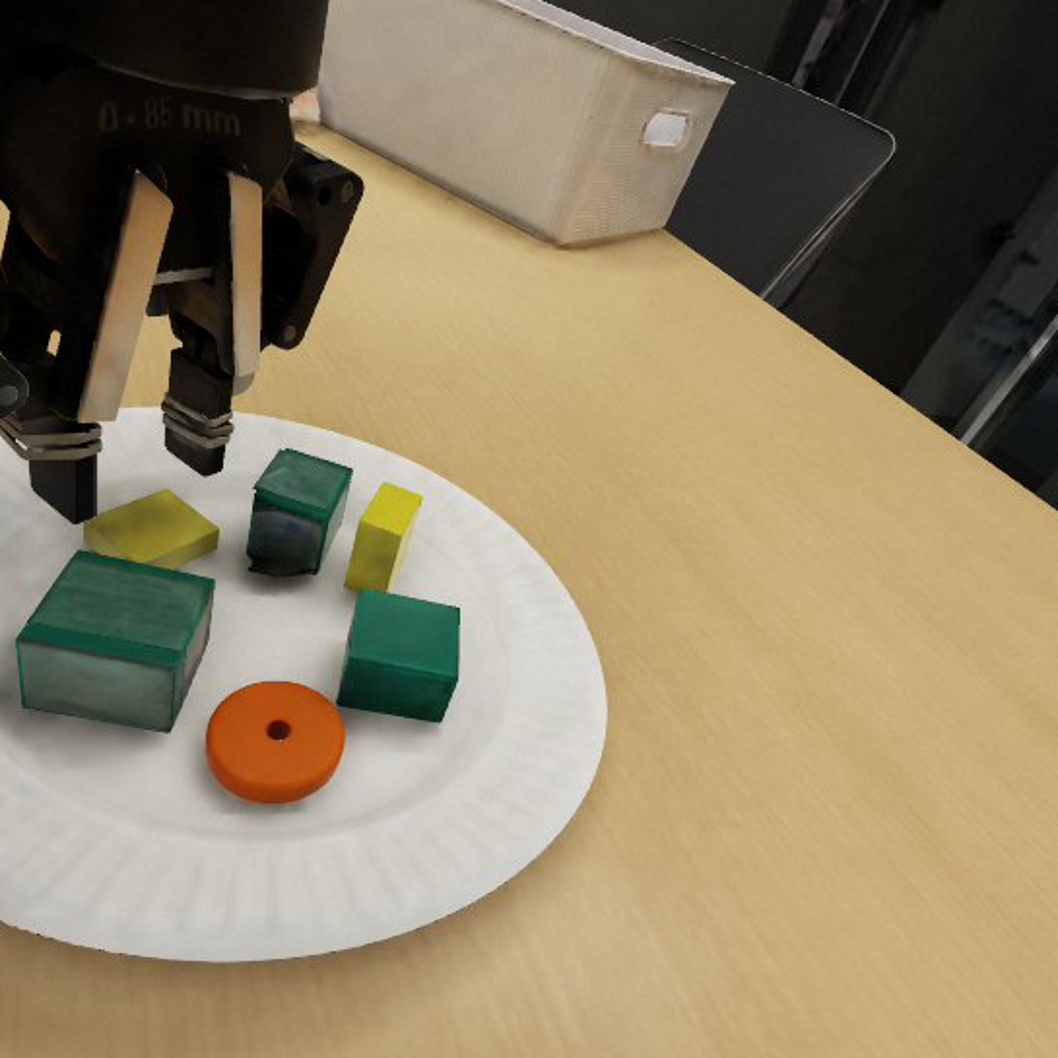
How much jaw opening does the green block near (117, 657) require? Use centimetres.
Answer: 4.6
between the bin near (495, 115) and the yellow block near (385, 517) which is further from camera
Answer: bin
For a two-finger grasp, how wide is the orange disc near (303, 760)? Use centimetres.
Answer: 3.7
